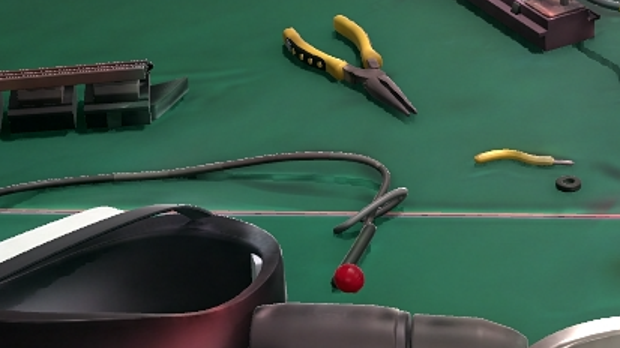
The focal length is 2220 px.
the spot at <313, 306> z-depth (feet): 4.0
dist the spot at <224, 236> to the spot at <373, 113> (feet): 0.9
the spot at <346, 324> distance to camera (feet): 3.9
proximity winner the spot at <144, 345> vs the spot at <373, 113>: spot at <144, 345>
